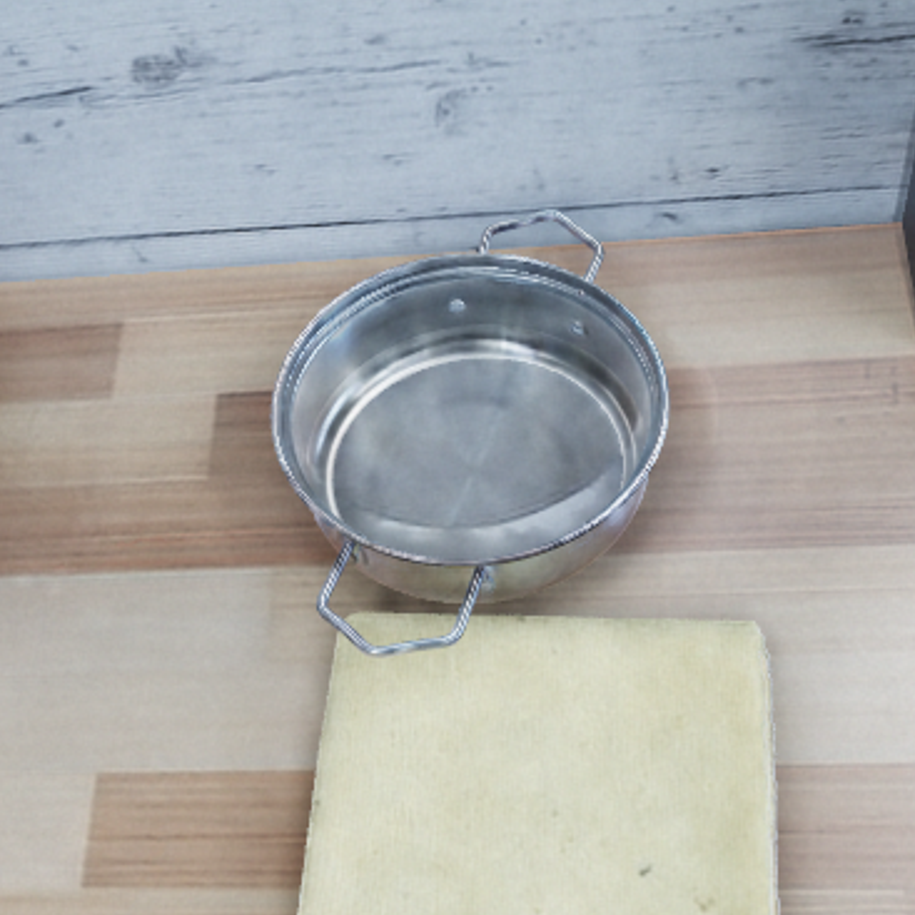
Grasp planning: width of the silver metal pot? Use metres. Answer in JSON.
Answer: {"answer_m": 0.096}
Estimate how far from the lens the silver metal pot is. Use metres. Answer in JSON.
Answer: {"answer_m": 0.447}
